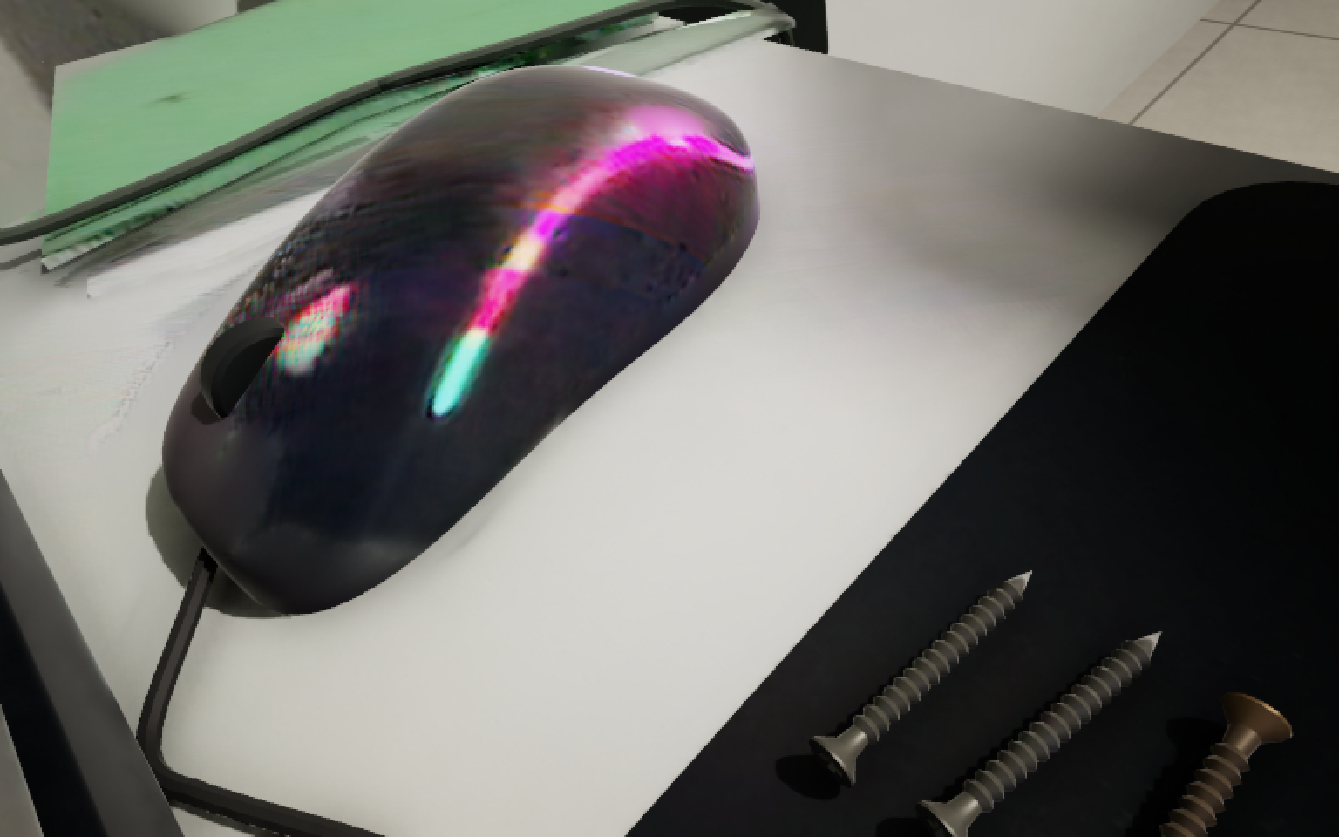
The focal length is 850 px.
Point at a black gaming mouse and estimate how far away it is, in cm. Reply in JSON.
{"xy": [415, 326], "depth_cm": 13.2}
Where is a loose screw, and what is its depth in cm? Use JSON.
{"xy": [956, 823], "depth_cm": 9.1}
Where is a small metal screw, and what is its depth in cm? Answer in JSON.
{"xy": [1243, 712], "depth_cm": 9.2}
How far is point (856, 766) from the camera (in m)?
0.103
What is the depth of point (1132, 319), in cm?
14.2
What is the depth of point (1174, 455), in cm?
12.3
